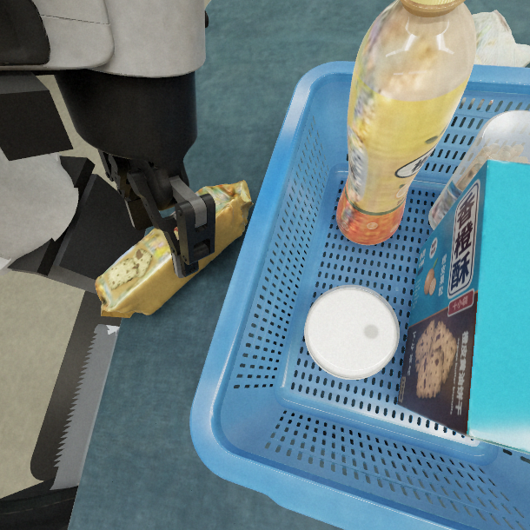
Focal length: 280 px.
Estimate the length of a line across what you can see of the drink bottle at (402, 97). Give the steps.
Real size ~ 18.5 cm
Edge pixels: (354, 242), (433, 5)
Size in the image = sqrt((433 - 354)**2 + (242 - 5)**2) = 250 px
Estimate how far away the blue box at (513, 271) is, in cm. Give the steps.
Real size ~ 15.9 cm
Edge pixels: (493, 444), (526, 163)
Size in the image = sqrt((526 - 493)**2 + (444 - 163)**2) = 283 px
Depth = focal length * real size / size in the image = 280 * 15.9 / 283 = 15.7 cm
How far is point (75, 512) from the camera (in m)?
0.271
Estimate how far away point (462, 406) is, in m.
0.140
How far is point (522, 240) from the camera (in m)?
0.154
